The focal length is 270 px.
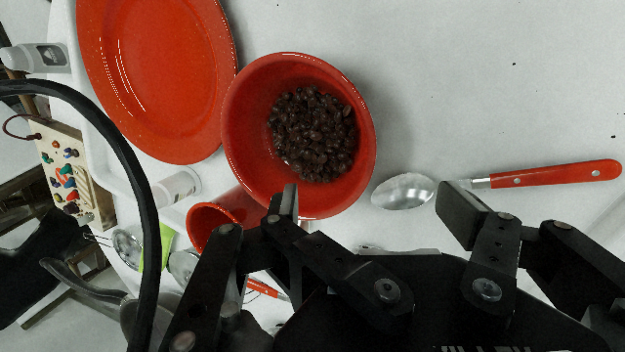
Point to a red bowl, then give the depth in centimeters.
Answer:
[257,164], 31.3 centimeters

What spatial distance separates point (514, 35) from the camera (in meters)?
0.208

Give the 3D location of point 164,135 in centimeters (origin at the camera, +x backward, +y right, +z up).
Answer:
(-38.1, -20.8, 5.7)

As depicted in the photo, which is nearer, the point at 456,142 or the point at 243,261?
the point at 243,261

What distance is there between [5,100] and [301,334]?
1646 millimetres

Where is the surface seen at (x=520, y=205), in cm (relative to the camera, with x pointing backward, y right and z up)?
(-25.0, 19.1, -2.7)

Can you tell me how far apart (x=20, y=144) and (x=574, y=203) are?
5.019 ft

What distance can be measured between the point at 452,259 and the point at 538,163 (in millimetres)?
205

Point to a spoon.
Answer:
(583, 168)

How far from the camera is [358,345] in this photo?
0.065 metres

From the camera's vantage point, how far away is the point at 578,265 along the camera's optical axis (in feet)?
0.303

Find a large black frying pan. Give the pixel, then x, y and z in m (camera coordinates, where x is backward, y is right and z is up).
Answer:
[132,303], at (-0.584, -0.389, -0.275)

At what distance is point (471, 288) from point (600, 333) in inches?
1.49

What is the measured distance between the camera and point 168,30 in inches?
12.81

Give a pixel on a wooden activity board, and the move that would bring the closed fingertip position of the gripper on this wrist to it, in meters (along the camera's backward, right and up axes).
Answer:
[84,198], offset (-0.334, -0.458, -0.035)

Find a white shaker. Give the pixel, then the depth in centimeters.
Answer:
(52,60), 40.0 centimeters

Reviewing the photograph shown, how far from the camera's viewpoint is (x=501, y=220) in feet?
0.370

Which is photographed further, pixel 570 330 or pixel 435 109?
pixel 435 109

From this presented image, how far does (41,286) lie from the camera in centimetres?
111.4

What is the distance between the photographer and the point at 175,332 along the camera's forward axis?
6.8 centimetres

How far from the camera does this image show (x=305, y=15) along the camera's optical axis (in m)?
0.261

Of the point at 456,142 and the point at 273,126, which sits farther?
the point at 273,126
